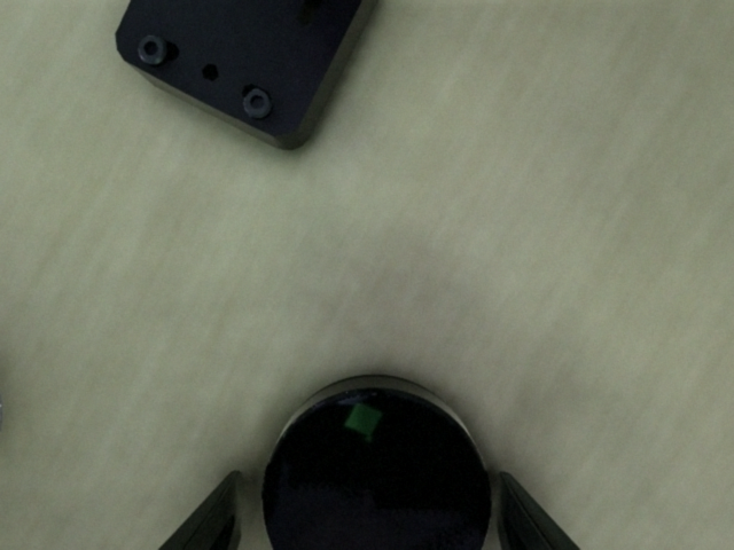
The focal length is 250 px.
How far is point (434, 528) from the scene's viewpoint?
0.09 meters

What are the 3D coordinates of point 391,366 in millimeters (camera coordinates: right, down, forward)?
(10, 37, 101)

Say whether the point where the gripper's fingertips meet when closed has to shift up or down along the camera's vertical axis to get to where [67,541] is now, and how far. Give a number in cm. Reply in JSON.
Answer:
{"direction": "down", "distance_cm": 3.1}

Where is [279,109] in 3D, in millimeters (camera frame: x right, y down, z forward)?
(-29, -55, 84)

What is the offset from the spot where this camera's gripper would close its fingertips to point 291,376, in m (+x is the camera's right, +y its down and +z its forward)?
(-0.030, -0.039, 0.006)

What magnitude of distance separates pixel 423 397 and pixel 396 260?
51 millimetres

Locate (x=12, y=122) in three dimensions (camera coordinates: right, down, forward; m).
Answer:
(-0.142, -0.061, 0.100)

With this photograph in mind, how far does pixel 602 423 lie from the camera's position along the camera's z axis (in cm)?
10.0

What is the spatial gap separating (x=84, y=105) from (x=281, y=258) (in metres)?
0.10

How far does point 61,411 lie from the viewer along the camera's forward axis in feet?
0.34

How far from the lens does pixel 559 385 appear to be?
3.92 inches

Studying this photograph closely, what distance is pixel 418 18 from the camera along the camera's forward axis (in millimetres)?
97

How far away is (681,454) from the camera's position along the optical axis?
0.10m

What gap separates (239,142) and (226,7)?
0.131 feet

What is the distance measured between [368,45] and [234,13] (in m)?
0.05

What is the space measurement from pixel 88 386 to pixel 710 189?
0.849 ft

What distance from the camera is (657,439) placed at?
0.10 m

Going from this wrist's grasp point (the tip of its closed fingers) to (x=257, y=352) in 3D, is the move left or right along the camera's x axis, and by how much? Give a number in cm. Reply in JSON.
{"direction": "left", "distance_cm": 4.4}

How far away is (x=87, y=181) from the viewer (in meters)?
0.10

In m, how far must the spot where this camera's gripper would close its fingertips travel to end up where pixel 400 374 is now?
0.04

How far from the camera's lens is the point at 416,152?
9.8 centimetres

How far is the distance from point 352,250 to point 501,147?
0.232 ft
